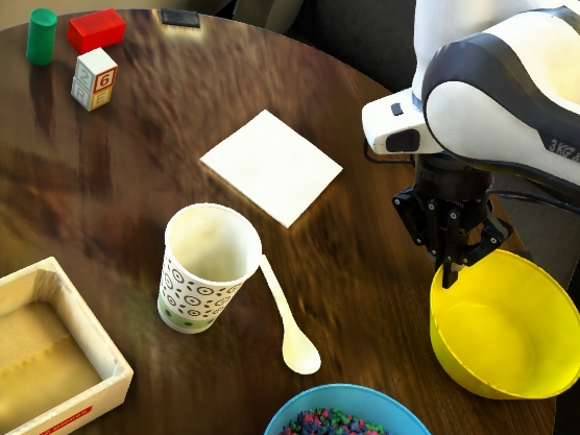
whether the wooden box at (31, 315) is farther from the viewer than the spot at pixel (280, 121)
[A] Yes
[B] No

B

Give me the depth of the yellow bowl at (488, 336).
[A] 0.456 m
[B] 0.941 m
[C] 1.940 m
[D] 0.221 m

B

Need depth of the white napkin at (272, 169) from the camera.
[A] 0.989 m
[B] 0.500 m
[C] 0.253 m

A

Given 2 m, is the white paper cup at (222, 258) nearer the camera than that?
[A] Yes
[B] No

A

